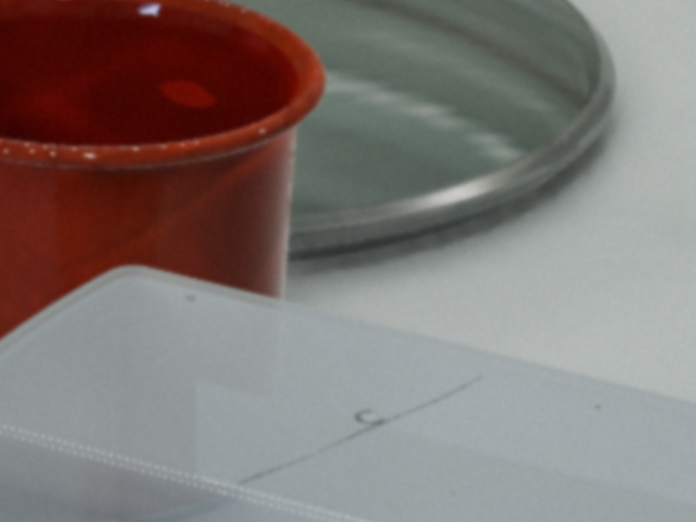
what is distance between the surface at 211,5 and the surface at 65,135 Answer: It's about 0.042 m.
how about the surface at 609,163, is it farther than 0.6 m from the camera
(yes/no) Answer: Yes.
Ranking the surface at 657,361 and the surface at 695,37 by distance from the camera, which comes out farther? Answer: the surface at 695,37
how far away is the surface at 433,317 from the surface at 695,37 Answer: Close to 0.192 m.
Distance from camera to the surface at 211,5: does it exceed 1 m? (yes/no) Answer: No.
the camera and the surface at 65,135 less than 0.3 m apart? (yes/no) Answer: No.
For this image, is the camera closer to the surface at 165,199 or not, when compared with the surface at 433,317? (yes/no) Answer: Yes.
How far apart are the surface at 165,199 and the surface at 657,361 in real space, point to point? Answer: 0.154 m
